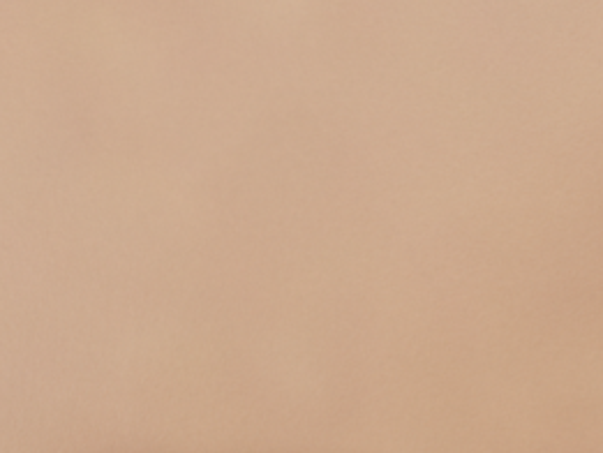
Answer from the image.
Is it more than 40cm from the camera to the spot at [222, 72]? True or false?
False
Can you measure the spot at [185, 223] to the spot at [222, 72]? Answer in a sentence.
I'd say 2.2cm.
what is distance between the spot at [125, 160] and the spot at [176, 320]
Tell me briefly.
Looks like 2.3cm.
